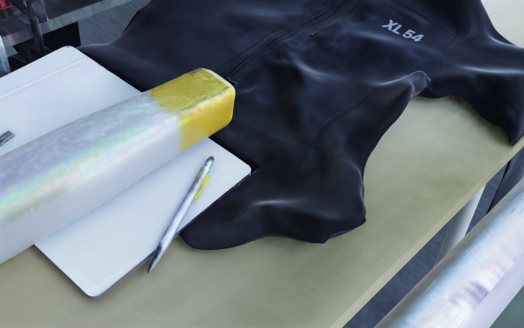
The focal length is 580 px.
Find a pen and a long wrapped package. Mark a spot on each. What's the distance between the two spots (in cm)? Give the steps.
Pen: at (190, 195), depth ≈ 54.2 cm
Long wrapped package: at (98, 170), depth ≈ 49.5 cm
Offset across the image ≈ 7.6 cm
Depth offset = 54.2 − 49.5 = 4.7 cm
Straight-line distance = √(offset across the image² + depth offset²) = √(7.6² + 4.7²) = 8.9 cm
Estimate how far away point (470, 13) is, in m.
0.796
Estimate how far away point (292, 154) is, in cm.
58.6
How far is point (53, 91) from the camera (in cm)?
64.2
